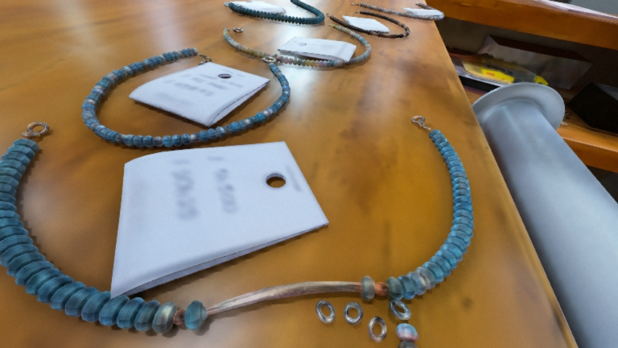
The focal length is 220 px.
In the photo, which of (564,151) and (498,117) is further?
(498,117)

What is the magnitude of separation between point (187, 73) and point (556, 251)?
5.20 inches

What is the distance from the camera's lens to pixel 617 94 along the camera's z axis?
563 mm

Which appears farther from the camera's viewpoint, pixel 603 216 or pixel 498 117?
pixel 498 117

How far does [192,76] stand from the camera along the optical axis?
0.272 ft

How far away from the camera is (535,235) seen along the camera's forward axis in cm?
7.2

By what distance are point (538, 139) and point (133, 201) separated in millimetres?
137

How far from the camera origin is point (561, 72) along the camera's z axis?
69.6 centimetres

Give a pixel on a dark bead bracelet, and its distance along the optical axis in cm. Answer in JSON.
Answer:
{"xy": [407, 33], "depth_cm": 17.2}

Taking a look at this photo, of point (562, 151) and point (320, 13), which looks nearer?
point (562, 151)

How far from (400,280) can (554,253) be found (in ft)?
0.193

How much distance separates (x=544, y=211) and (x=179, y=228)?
0.342 feet

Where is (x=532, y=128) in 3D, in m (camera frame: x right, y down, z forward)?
(0.096, -0.020, 0.096)

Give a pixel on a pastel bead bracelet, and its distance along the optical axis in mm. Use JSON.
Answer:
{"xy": [298, 60], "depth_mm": 106}

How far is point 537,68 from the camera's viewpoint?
2.316 feet

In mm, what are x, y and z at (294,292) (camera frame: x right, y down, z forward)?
(-2, 20, 37)

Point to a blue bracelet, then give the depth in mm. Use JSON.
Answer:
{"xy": [88, 109], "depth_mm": 63}

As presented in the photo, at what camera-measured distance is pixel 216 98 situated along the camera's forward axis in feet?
0.240

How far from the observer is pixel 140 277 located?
0.115 feet

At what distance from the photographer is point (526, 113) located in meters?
0.105
